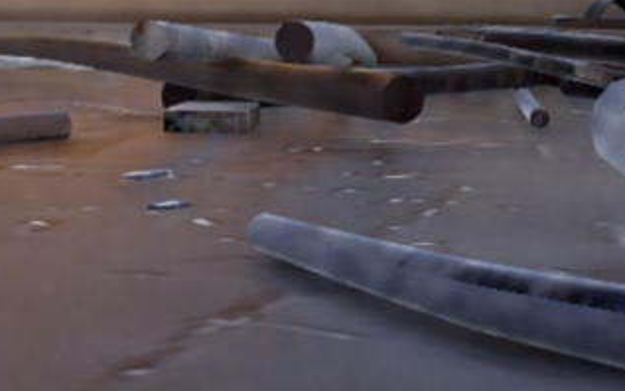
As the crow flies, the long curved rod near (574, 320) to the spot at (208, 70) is 0.825m.
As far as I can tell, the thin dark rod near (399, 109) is 0.992m from the camera.
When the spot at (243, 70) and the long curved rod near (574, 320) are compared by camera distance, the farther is the spot at (243, 70).
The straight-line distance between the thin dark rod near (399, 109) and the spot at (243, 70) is 0.199m.
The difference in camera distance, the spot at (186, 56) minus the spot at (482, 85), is -0.626m.
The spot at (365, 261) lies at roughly 0.491m from the camera.
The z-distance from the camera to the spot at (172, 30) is 0.954m.
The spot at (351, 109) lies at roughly 1.026m from the camera.
